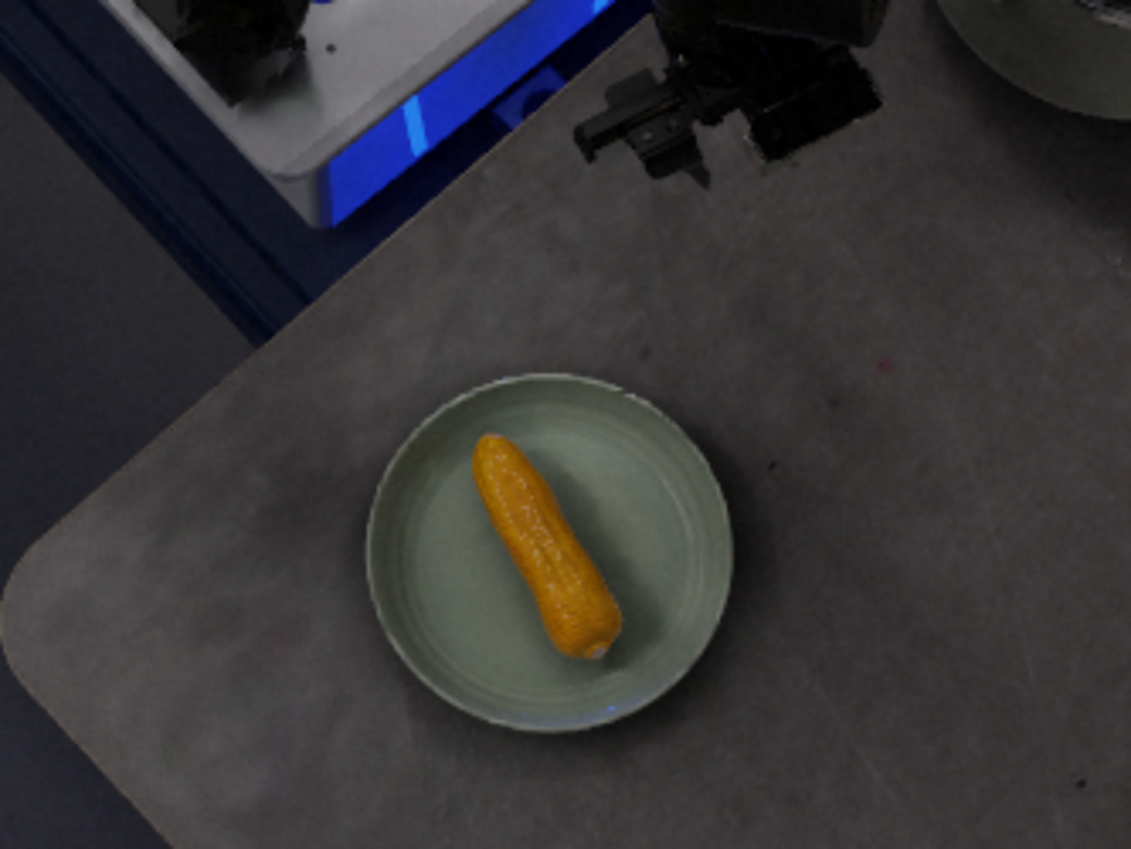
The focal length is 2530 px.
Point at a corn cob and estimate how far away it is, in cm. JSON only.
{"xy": [514, 517], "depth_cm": 133.6}
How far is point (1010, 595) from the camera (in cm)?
139.8
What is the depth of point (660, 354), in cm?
142.0
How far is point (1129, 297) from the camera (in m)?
1.47
